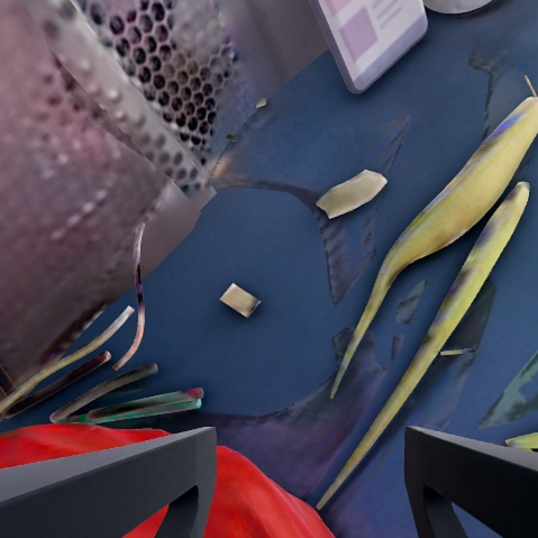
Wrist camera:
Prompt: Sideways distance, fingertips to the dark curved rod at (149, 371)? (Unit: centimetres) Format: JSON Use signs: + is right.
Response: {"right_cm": -10.1}

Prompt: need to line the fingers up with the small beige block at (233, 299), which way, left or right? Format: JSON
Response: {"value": "left"}

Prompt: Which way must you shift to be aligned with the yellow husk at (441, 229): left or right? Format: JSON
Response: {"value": "right"}

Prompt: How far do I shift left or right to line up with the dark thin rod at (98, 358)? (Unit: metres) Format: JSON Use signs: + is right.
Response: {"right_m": -0.142}

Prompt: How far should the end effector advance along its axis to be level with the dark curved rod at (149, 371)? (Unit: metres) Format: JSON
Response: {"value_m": 0.139}

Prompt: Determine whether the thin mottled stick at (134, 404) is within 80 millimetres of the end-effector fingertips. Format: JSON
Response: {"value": false}

